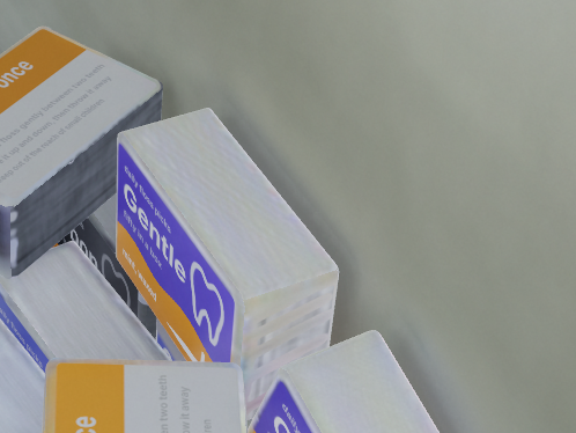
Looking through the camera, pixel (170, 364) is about 20.3 in away.
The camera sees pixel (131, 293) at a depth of 23.8 in.
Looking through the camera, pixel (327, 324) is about 21.1 in away.
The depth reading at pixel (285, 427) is 19.7 in.
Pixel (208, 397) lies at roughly 20.0 in from the camera.
